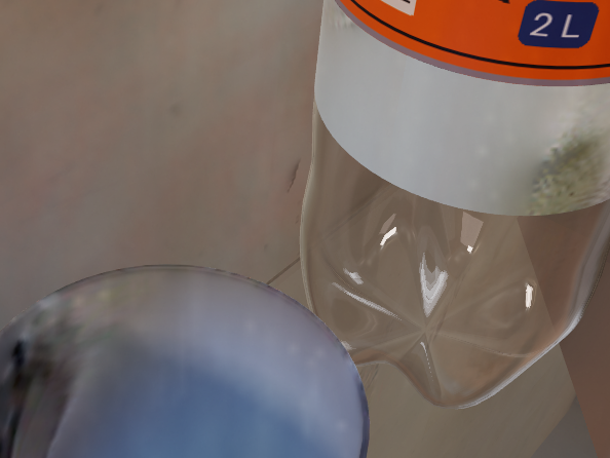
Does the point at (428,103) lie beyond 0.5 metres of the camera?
No.
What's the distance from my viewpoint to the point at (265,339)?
0.257 metres.
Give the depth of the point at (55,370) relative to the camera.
0.252 metres.
